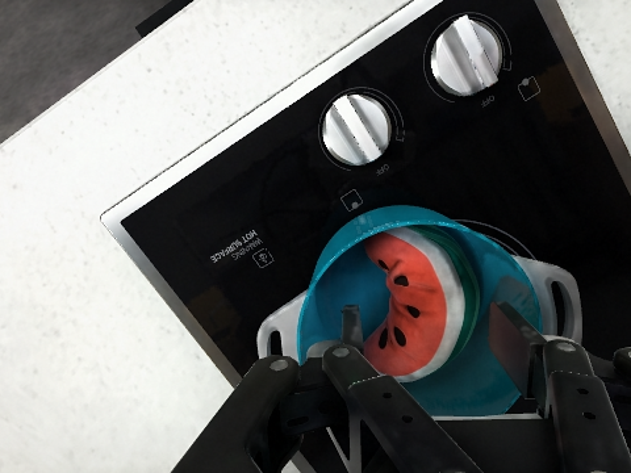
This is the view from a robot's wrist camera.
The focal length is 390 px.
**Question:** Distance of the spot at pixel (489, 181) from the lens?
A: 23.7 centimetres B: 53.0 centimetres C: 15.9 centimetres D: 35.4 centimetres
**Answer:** A

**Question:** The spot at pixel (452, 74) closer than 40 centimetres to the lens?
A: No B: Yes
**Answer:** B

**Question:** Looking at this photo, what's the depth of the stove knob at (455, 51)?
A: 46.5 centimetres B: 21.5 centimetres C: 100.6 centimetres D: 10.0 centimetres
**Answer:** B

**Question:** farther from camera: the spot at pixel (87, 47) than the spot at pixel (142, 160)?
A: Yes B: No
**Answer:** A

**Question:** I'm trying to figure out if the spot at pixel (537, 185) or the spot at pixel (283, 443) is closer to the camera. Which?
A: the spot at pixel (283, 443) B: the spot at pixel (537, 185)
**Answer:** A

